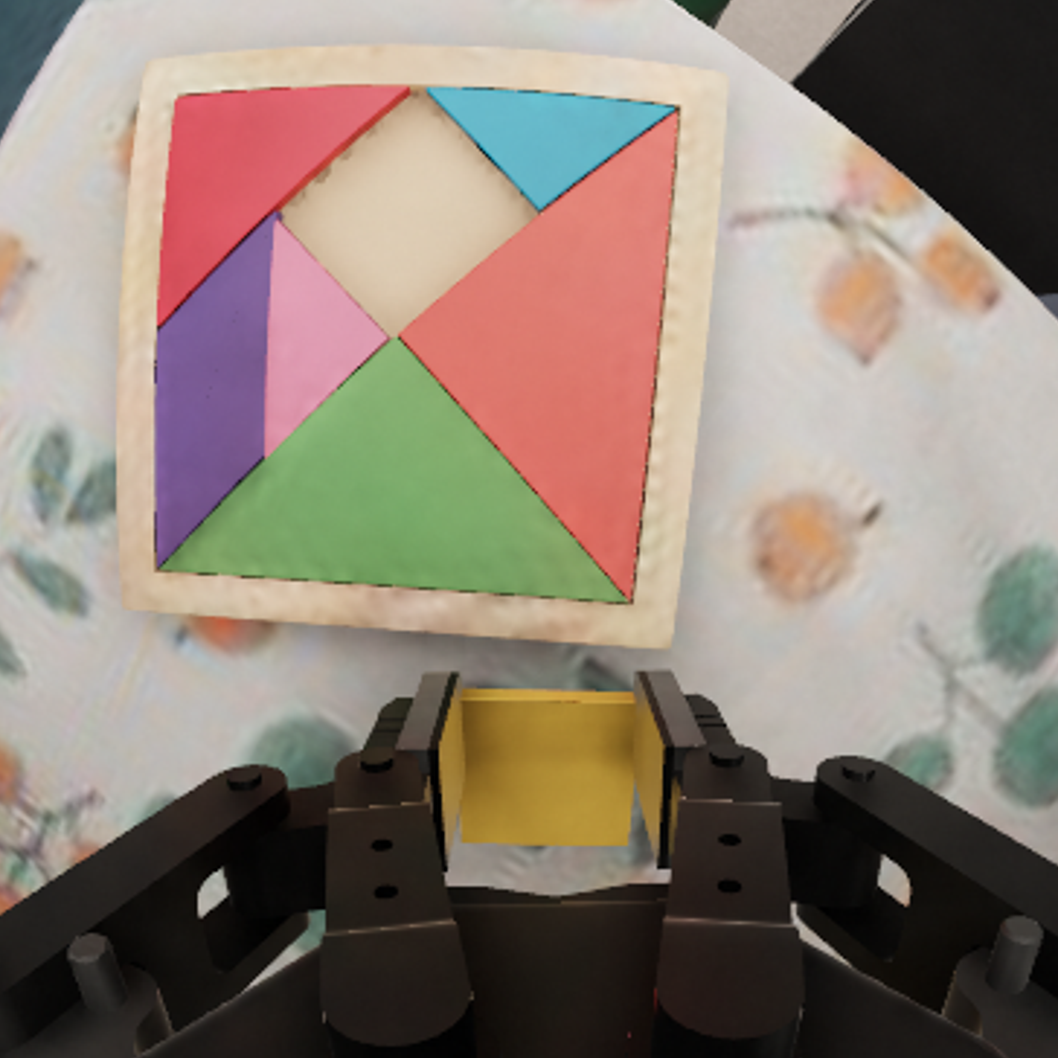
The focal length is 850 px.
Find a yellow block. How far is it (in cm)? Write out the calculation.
Position in the image: (515, 797)
Edge pixels: (465, 767), (632, 767)
Apparent size = 632 - 465 = 167 px
Actual size ≈ 3.3 cm
Distance = focal length × actual size / apparent size = 850 × 3.3 / 167 = 16.8 cm
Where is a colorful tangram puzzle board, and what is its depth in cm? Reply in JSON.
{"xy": [425, 172], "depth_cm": 14.8}
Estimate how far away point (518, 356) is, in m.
0.156
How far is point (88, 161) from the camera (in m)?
0.145
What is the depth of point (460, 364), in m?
0.156
